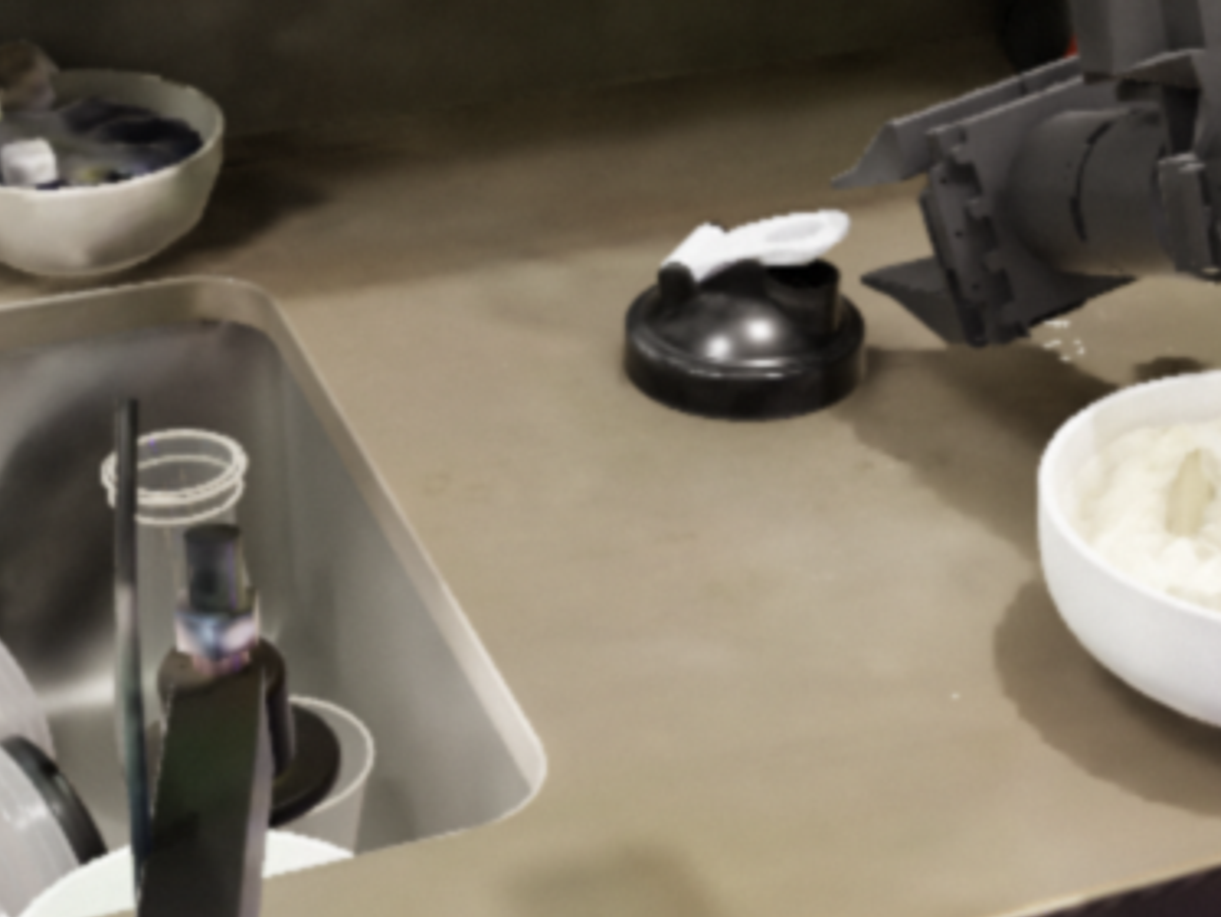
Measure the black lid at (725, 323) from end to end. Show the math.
Physical size ≈ 9.4 cm
Endpoints: (625, 335), (857, 309)
Apparent size = sqrt((857 - 625)^2 + (335 - 309)^2) = 233 px
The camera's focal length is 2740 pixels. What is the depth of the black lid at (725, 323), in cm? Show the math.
Depth = focal length * physical size / apparent size = 2740 * 9.4 / 233 = 110.5 cm
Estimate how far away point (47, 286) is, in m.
1.130
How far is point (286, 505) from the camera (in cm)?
119.3
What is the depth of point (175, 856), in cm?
53.2
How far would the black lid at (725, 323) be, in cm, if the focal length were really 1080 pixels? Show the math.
Depth = focal length * physical size / apparent size = 1080 * 9.4 / 233 = 43.6 cm
